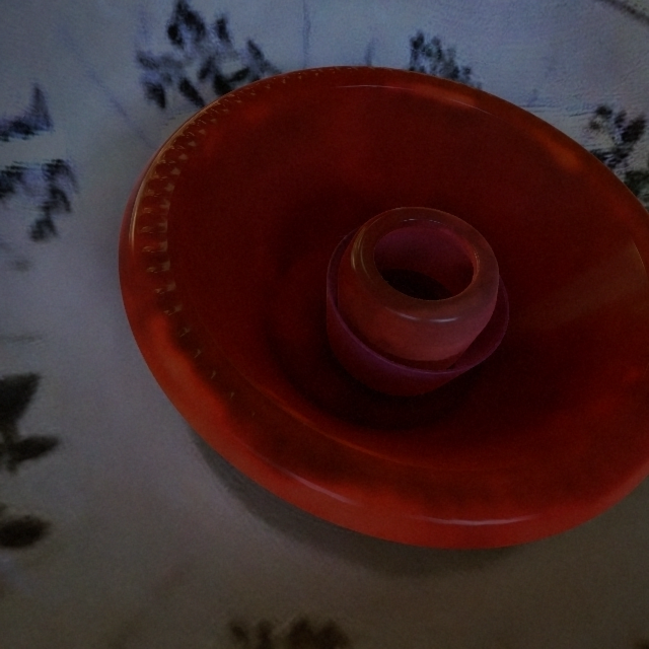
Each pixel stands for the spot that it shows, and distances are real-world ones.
how far away is the point at (355, 155) from the point at (571, 339)
Answer in a sentence. -> As the crow flies, the point at (571, 339) to the point at (355, 155) is 0.093 m.
how far away is the point at (365, 71) from the point at (84, 360)
Answer in a sentence. -> As the crow flies, the point at (84, 360) to the point at (365, 71) is 0.128 m.
how far away is the point at (502, 83) from the point at (508, 327)
Answer in a sentence. -> As the crow flies, the point at (508, 327) to the point at (502, 83) is 0.123 m.
does the point at (508, 327) sit further than 0.08 m away from the lens
Write 1 for yes and 0 for no. -> 1
Depth reading at the point at (613, 452)? Answer in a sentence. -> Relative to the camera, the point at (613, 452) sits at a depth of 0.103 m.
Which is the more distant of the point at (502, 83) and the point at (571, 339)? Answer in a sentence. -> Between the point at (502, 83) and the point at (571, 339), the more distant from the lens is the point at (502, 83).
So which is further, the point at (84, 360) or the point at (355, 155)? Answer in a sentence. -> Of the point at (84, 360) and the point at (355, 155), the more distant from the viewpoint is the point at (355, 155).
What is the depth value of the point at (365, 71)? Answer in a sentence. -> Measured from the camera, the point at (365, 71) is 0.160 m away.
